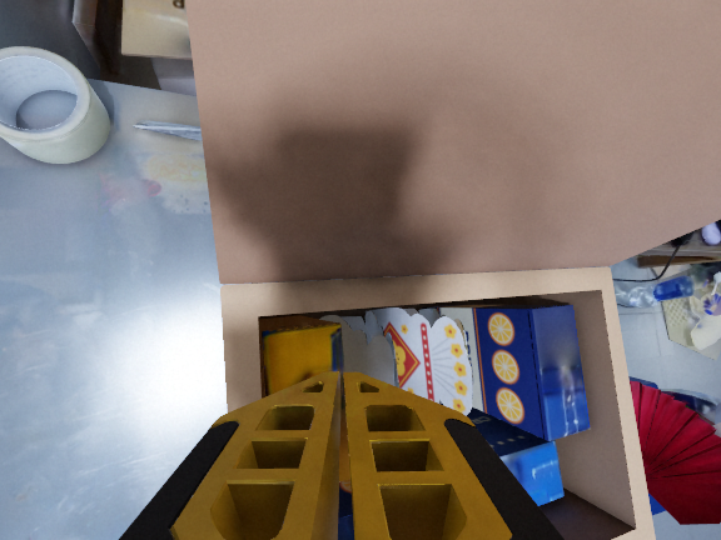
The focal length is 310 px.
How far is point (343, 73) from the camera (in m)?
0.074
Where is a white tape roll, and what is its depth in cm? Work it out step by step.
Pixel: (8, 73)
Edge pixels: (10, 143), (69, 61)
Span in the image = sqrt((69 - 10)**2 + (143 - 61)**2) = 101 px
Actual span ~ 9.9 cm
Depth = focal length * actual span / span in the image = 310 * 9.9 / 101 = 30.4 cm
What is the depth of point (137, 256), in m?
0.343
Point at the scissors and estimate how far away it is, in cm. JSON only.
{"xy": [144, 124], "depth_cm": 35.9}
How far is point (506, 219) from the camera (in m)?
0.157
